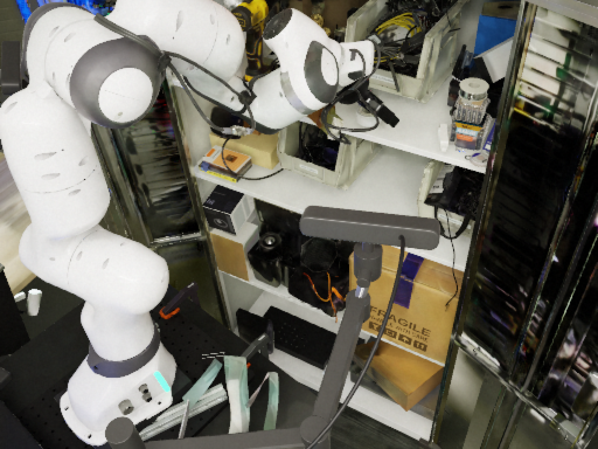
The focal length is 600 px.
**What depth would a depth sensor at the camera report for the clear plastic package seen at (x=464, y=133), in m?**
1.27

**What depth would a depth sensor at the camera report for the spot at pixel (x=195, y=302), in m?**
1.39

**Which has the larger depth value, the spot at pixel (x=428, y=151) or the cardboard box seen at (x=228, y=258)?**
cardboard box seen at (x=228, y=258)

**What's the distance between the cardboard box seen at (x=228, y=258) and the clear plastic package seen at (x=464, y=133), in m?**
1.00

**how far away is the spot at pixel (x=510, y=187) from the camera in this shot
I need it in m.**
1.20

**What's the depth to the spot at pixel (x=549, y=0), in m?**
0.92

